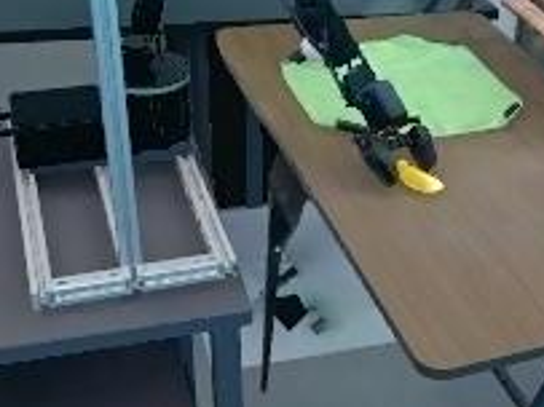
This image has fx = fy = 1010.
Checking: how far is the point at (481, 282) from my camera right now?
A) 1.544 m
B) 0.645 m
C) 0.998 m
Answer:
C
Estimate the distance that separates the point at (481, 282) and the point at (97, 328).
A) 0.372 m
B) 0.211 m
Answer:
A
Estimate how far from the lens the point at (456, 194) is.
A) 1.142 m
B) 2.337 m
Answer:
A
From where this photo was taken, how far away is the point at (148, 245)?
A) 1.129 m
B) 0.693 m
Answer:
A
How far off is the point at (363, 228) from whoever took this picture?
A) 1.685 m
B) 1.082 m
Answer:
B
